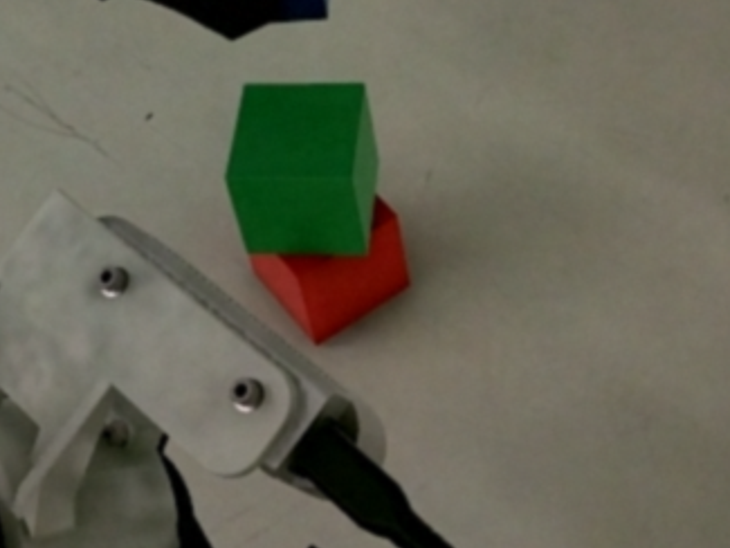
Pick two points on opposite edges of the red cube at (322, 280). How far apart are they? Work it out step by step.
Actual span ≈ 6.0 cm
Endpoints: (279, 302), (401, 243)
Apparent span = √((401 − 279)² + (302 − 243)²) = 136 px
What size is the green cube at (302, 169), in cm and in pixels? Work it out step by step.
Actual span ≈ 6.9 cm
Endpoints: (302, 83), (302, 253)
Apparent span = 253 − 83 = 170 px
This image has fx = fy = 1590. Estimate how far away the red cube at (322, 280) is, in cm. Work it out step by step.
Distance = focal length × actual span ÷ apparent span = 1590 × 6.0 ÷ 136 = 70.1 cm
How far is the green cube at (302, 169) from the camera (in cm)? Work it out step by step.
Distance = focal length × actual span ÷ apparent span = 1590 × 6.9 ÷ 170 = 64.5 cm
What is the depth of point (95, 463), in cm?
37.4
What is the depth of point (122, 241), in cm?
35.9
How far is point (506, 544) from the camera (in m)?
0.60
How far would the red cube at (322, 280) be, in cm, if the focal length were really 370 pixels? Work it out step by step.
Distance = focal length × actual span ÷ apparent span = 370 × 6.0 ÷ 136 = 16.3 cm
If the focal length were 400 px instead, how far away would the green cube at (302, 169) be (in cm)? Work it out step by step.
Distance = focal length × actual span ÷ apparent span = 400 × 6.9 ÷ 170 = 16.2 cm
